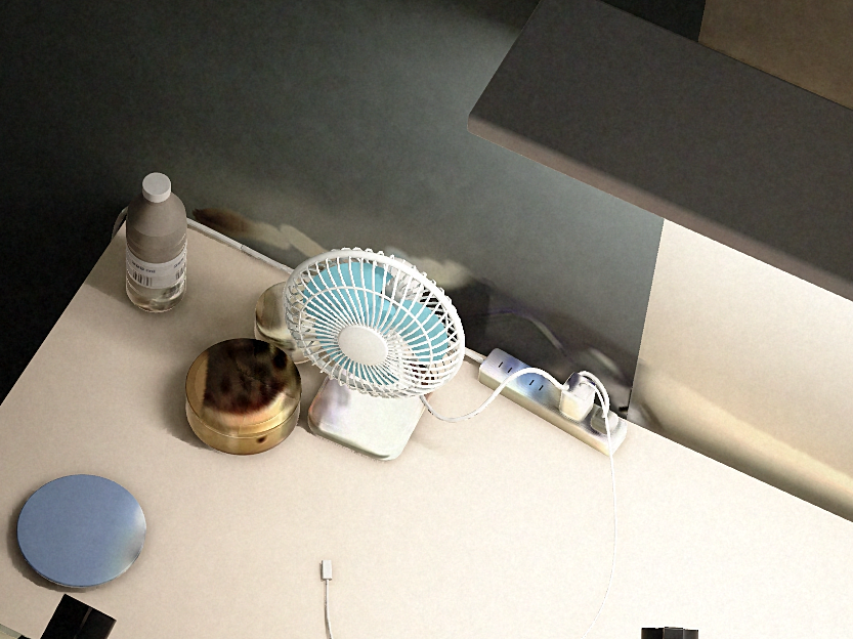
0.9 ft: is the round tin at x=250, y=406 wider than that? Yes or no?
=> No
